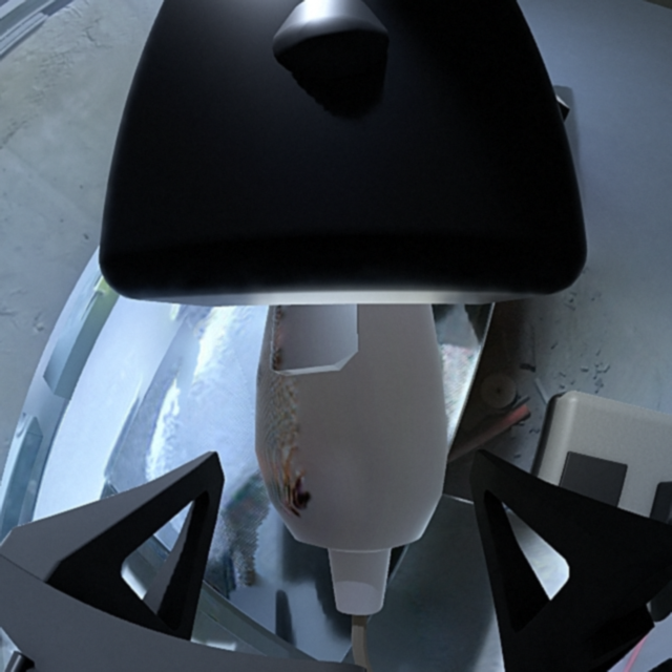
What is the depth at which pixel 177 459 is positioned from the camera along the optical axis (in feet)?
0.597

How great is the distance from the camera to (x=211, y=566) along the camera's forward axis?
0.147 meters

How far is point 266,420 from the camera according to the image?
95 mm

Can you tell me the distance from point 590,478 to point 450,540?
0.609 m

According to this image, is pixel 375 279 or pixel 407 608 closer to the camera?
pixel 375 279

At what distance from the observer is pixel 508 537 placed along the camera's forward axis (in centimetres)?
8.2

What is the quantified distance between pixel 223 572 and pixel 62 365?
0.806ft

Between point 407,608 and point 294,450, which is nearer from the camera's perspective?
point 294,450

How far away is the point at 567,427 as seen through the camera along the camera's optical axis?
0.563 metres

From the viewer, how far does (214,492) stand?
0.102 meters

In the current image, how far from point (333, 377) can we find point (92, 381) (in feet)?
0.900

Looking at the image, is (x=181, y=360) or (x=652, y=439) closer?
(x=181, y=360)

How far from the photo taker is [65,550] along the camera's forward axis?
0.038 metres

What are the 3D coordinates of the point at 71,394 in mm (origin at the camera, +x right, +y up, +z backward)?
(-257, -57, -257)

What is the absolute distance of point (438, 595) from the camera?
12.1cm

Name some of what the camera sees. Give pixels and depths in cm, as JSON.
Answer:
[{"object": "dark grey disc", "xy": [511, 383], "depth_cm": 80.9}, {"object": "red bar", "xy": [477, 441], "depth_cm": 77.9}, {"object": "pale teal bar", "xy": [84, 326], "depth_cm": 25.8}]

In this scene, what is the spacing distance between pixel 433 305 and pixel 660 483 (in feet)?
2.397

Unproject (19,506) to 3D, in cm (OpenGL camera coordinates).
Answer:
(-36.9, -19.9, -23.4)
